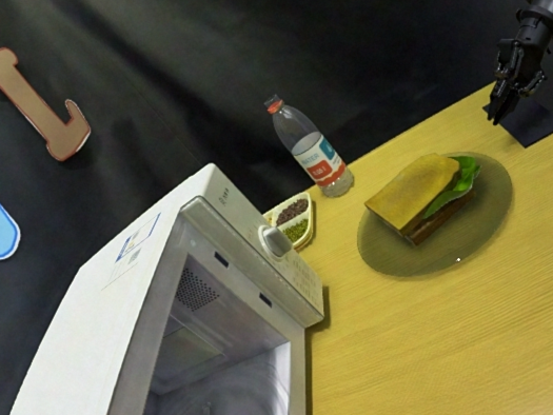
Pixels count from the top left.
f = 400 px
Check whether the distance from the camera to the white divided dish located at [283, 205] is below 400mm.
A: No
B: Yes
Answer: A
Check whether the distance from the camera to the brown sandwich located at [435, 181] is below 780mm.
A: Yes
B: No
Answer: A
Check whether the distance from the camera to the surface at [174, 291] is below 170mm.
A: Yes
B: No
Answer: B
